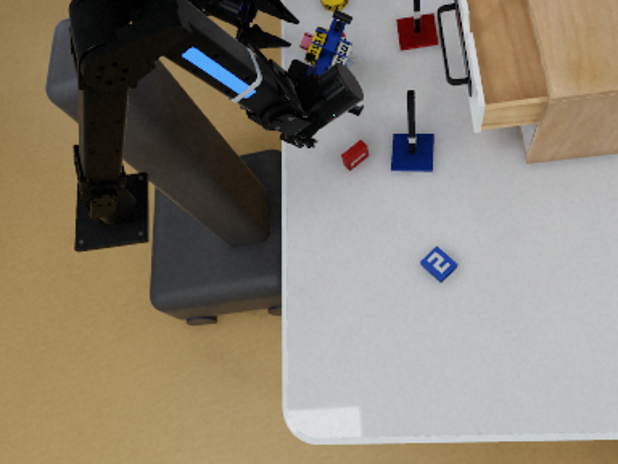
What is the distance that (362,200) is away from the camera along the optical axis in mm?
1020

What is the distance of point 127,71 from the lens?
1.810 ft

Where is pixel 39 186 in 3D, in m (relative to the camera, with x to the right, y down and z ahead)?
(-1.050, -0.178, 2.119)

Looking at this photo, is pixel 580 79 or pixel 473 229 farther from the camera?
pixel 473 229

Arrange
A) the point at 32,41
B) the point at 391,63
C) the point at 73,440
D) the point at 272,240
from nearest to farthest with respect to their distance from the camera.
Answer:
the point at 391,63, the point at 272,240, the point at 73,440, the point at 32,41

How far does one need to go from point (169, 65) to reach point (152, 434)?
4.598 feet

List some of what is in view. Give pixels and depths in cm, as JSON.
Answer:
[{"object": "red block", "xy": [354, 153], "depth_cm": 101.2}, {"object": "blue block", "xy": [444, 265], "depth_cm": 92.8}, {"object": "blue stand", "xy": [409, 153], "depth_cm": 102.4}, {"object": "red stand", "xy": [417, 33], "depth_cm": 111.9}]

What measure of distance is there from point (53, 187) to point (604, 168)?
1.886 m

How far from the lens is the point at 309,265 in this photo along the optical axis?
0.995 m

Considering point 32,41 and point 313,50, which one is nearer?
point 313,50

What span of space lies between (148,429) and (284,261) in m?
0.999

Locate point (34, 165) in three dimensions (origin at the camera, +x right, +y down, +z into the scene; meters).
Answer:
(-1.090, -0.265, 2.160)

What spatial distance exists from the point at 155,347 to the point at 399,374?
3.665 feet

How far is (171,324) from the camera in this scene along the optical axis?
1.810 metres

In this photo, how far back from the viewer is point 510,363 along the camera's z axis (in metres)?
0.873

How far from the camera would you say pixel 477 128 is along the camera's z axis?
2.919 feet

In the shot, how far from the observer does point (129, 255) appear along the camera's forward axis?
193.3 cm

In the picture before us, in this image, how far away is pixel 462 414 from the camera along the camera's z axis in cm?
85.9
